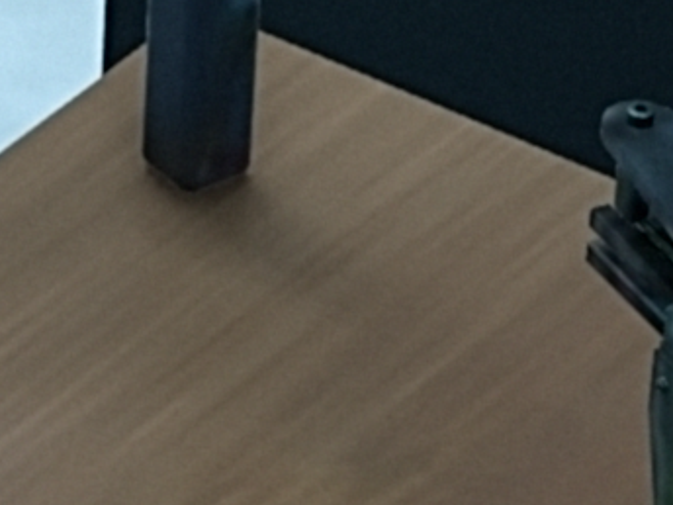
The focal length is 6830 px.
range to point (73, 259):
118.0 cm
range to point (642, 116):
104.5 cm
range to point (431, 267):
118.4 cm
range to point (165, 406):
114.6 cm
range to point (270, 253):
118.5 cm
